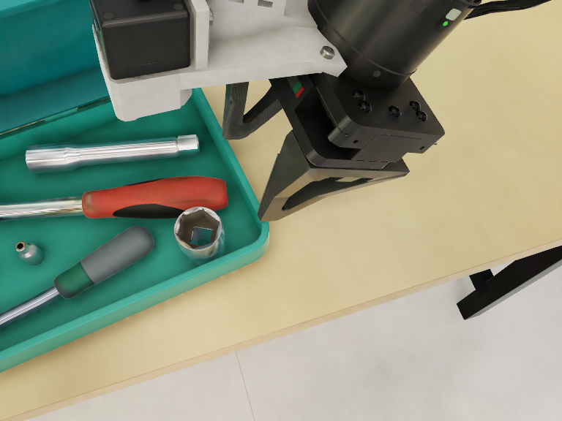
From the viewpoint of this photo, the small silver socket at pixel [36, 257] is 13.2 inches away.
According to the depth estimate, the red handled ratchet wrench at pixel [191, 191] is 13.6 inches from the camera.
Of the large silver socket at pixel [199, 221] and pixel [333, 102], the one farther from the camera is the large silver socket at pixel [199, 221].
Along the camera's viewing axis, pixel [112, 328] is 13.0 inches out.
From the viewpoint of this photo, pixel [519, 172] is 15.4 inches away.
